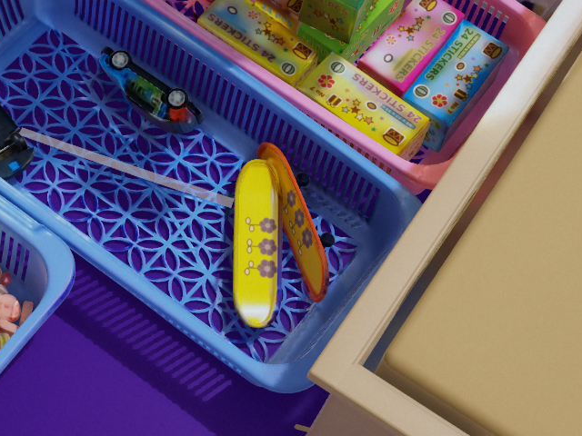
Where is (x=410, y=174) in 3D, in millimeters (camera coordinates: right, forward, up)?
(62, 700, 22)

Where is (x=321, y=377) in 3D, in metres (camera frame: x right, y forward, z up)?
(0.012, 0.553, -0.065)

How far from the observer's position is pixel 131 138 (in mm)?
739

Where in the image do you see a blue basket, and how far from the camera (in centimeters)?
(403,205), 69.2 centimeters

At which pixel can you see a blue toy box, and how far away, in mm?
(438, 94), 736 mm

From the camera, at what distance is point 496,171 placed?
2.483 ft

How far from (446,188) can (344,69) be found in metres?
0.157

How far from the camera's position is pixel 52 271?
0.655 meters

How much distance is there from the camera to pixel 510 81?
63.0cm

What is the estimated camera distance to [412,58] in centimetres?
74.4

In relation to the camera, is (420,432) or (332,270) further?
(332,270)

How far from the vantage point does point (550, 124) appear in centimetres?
61.3

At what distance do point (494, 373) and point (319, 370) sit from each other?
0.236ft

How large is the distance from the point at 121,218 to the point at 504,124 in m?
0.216

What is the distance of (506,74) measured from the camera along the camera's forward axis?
2.572ft

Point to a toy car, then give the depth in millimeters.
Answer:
[152,99], 721 millimeters

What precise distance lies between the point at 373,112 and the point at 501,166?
86 mm

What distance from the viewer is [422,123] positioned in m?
0.726

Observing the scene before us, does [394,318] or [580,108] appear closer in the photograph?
[580,108]

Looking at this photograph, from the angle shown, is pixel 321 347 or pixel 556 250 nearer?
pixel 556 250
